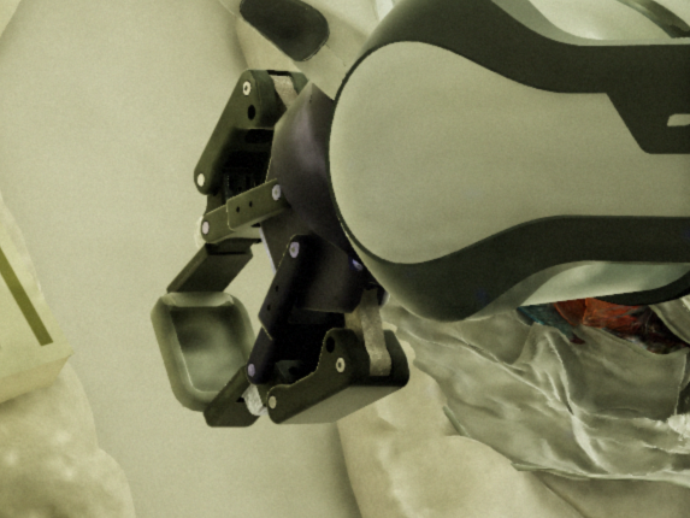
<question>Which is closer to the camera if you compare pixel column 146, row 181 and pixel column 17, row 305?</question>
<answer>pixel column 17, row 305</answer>
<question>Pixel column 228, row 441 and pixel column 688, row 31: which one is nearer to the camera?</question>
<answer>pixel column 688, row 31</answer>
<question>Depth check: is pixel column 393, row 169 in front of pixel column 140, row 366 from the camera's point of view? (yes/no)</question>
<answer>yes</answer>
